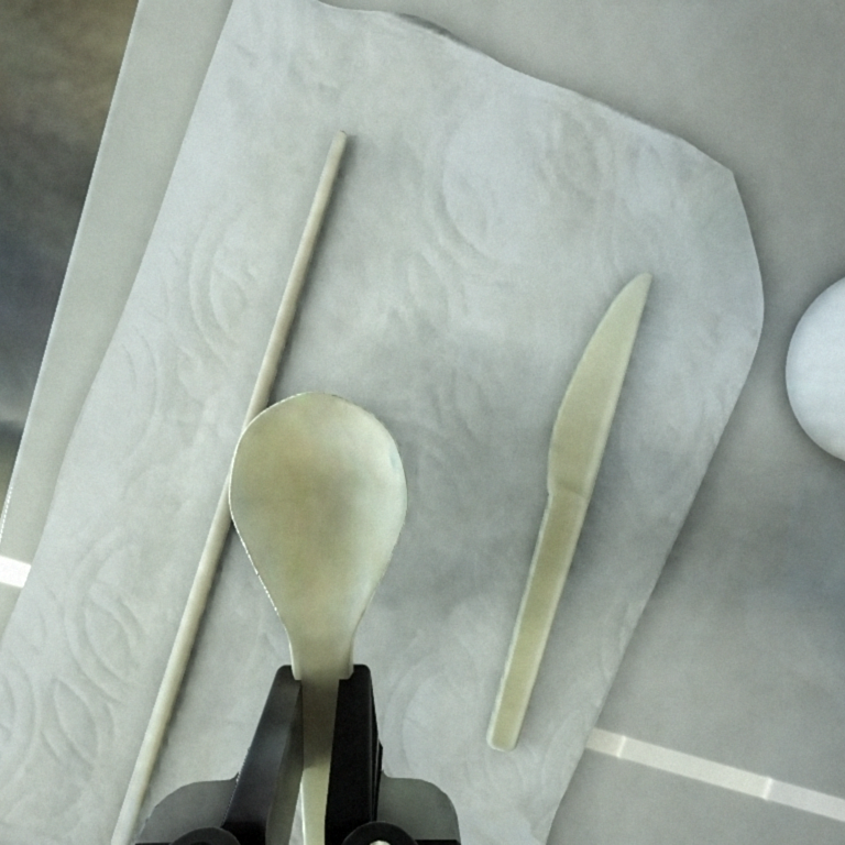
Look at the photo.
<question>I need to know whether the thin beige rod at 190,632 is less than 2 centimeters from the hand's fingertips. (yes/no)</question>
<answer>No.</answer>
